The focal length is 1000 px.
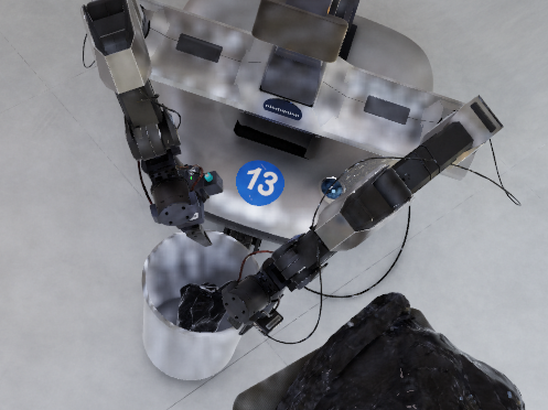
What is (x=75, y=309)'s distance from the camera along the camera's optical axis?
206.3 centimetres

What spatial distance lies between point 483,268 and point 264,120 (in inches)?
24.88

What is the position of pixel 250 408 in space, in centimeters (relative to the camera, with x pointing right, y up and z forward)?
(-3.5, -31.1, 152.9)

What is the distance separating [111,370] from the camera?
6.572 feet

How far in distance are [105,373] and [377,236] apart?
69.9 cm

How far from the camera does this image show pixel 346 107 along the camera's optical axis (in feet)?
6.434

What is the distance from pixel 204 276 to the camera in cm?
202.4

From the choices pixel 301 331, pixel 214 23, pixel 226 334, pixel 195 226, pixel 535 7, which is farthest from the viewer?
pixel 535 7

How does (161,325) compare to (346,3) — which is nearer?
(161,325)

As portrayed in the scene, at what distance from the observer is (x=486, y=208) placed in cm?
239.6

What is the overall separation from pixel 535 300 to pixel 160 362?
34.64 inches

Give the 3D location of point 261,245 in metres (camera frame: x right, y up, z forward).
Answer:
(-0.027, -0.089, 2.229)

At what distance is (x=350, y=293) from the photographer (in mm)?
2200

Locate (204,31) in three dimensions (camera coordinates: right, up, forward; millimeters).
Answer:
(-135, 337, 1959)

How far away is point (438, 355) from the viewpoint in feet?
5.183

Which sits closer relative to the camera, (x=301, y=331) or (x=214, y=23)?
(x=214, y=23)

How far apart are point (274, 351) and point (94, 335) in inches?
14.65

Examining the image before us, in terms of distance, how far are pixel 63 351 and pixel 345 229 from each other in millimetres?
755

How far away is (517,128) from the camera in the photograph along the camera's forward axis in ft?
8.383

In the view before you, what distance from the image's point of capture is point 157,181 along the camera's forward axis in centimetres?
156.8

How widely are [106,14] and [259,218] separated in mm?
627

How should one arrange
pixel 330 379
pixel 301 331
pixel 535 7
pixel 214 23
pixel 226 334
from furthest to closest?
pixel 535 7 > pixel 301 331 > pixel 214 23 > pixel 226 334 > pixel 330 379

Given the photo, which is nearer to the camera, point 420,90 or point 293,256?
point 293,256
